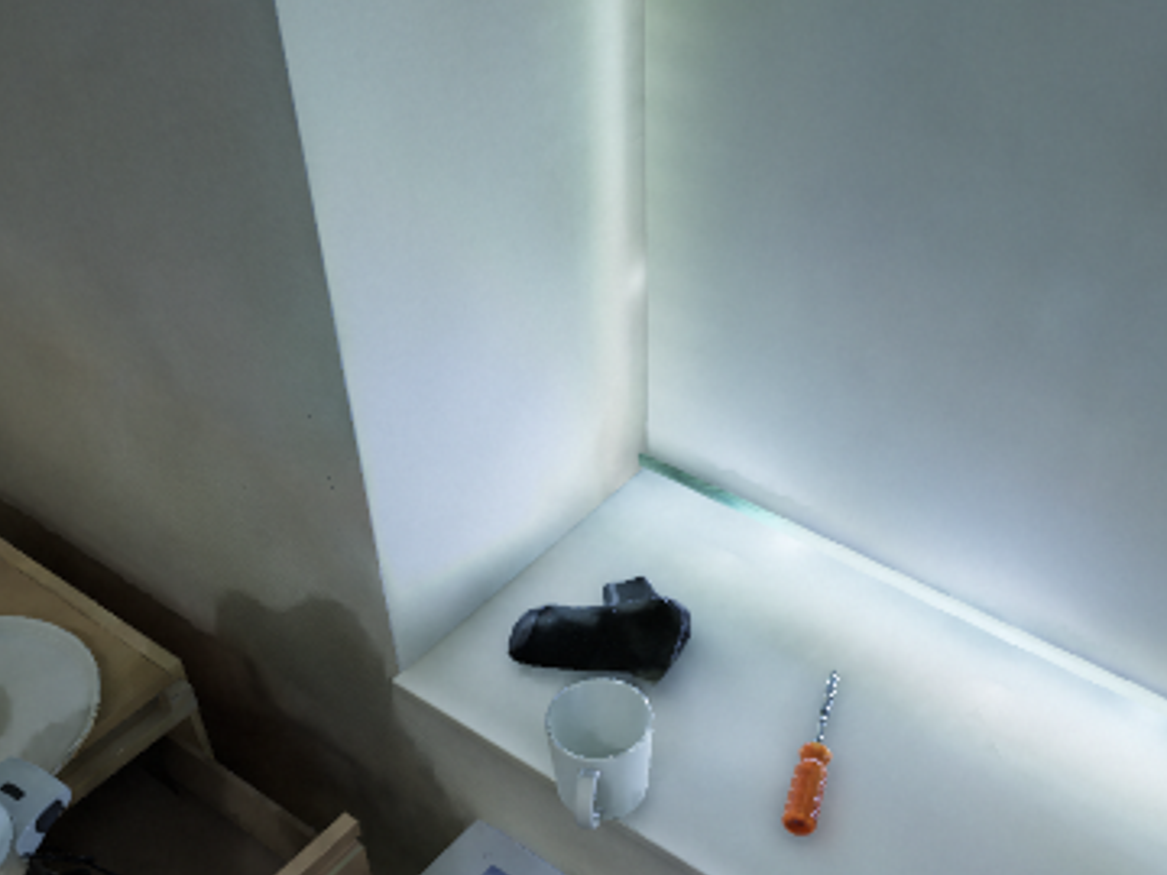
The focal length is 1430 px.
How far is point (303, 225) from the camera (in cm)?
107.8
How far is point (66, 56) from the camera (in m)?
1.148
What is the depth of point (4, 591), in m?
1.542
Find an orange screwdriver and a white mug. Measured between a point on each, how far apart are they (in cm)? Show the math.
Orange screwdriver: pixel (815, 772), depth ≈ 127.4 cm
White mug: pixel (588, 766), depth ≈ 119.9 cm
Difference across the image ≈ 19.8 cm
Depth difference = 127.4 − 119.9 = 7.5 cm
Total distance = √(difference across the image² + depth difference²) = √(19.8² + 7.5²) = 21.2 cm
